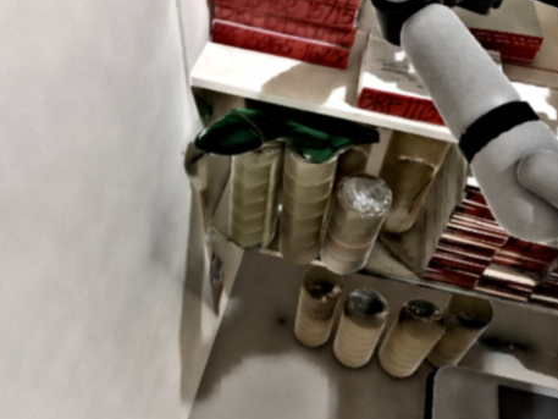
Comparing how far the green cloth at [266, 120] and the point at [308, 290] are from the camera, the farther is the point at [308, 290].
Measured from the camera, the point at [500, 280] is 987 millimeters away.
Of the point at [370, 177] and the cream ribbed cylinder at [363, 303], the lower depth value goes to the point at [370, 177].
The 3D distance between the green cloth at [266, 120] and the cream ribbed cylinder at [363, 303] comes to 598 millimeters.
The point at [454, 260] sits 975 millimeters from the camera.
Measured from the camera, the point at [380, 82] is 731 millimeters away.
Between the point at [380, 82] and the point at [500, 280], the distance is 508 millimeters.
